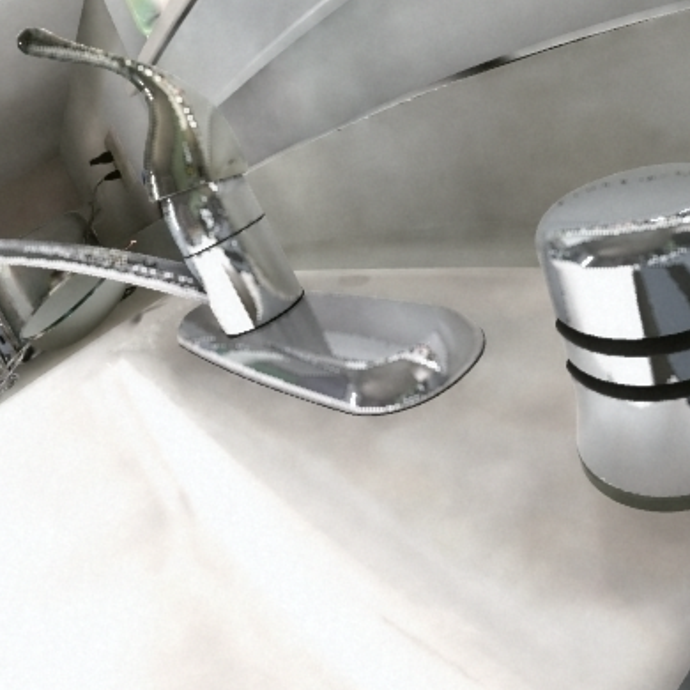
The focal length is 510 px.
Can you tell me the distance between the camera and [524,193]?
225 mm

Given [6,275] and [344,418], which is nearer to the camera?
[344,418]

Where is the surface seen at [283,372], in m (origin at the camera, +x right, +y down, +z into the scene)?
(-0.024, 0.011, 0.197)

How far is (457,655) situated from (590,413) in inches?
2.10

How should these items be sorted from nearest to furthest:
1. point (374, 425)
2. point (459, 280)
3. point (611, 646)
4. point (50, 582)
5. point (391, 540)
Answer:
point (611, 646)
point (391, 540)
point (374, 425)
point (459, 280)
point (50, 582)

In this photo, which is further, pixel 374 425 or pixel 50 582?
pixel 50 582

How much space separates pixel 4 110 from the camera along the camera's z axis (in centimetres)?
80.5

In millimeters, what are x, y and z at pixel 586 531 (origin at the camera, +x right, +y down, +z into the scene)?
(46, 36, 86)

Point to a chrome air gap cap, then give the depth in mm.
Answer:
[646, 400], 72 mm

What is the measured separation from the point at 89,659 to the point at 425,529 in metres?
0.426

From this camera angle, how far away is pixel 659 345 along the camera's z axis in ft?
0.217

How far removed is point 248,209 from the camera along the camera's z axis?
0.225m

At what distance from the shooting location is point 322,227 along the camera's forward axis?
0.387 metres

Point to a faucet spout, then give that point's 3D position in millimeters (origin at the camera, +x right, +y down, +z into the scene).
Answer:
(160, 275), at (-88, -33, 229)

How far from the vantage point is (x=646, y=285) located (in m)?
0.063

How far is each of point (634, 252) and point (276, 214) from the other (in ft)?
1.307

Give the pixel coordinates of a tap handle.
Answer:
(188, 147)

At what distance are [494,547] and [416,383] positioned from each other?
6.6 centimetres

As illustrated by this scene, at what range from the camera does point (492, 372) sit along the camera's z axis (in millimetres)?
150

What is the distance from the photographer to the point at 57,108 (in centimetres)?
100.6
